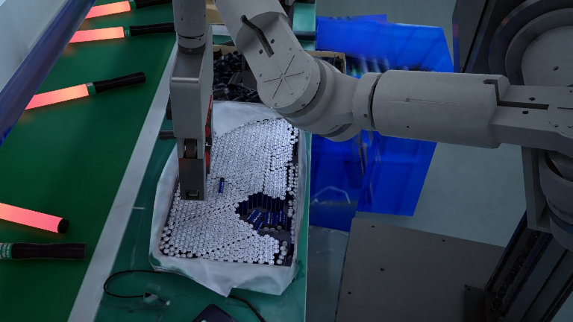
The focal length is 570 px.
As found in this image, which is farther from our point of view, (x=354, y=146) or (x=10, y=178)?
(x=354, y=146)

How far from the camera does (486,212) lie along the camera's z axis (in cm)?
223.2

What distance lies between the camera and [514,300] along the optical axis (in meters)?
1.212

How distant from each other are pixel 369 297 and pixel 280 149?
0.478 m

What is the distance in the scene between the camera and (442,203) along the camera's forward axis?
88.75 inches

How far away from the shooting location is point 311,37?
5.273 ft

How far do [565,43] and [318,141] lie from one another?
1.233 meters

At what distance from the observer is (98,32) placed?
5.048ft

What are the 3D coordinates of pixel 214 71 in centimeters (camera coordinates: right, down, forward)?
(-18.2, -22.5, 142.9)

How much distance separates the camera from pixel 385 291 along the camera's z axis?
56.51 inches

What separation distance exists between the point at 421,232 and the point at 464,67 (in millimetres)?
853

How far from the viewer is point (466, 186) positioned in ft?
7.655

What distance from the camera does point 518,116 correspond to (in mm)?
528

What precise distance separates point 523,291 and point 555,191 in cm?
73.8

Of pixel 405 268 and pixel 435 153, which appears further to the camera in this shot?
pixel 435 153

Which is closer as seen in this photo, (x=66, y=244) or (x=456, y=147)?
(x=66, y=244)

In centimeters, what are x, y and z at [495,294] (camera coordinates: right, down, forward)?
(51.0, 32.6, 138.5)
